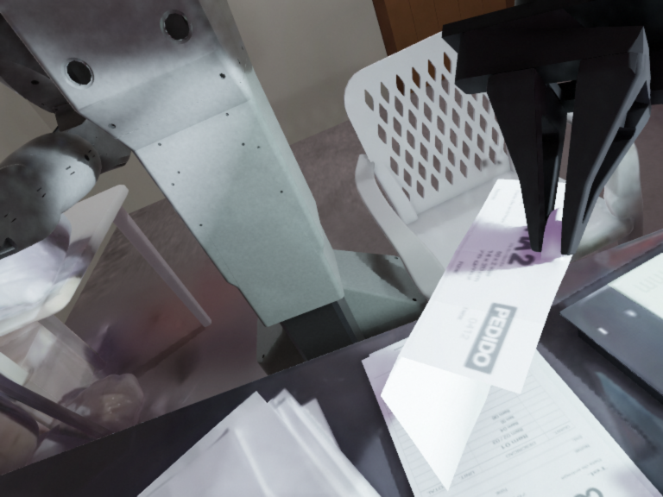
> The white paper form sheet located at (470, 342) is how far from the camera?
6.8 inches
> Check which of the surface at (508, 60) and the white plastic chair located at (413, 235) is farther from the camera.
The white plastic chair located at (413, 235)
> I'd like to know which is nearer the camera: the surface at (236, 226) or the surface at (484, 161).
The surface at (236, 226)
> If I'm looking through this camera, how far away is the surface at (599, 469)?
11.0 inches
> Next, the distance between the white plastic chair located at (413, 235) and the surface at (508, 60).
31.4 inches
> Seen from the camera, which is farther off, the surface at (656, 38) or the surface at (621, 178)?
The surface at (621, 178)
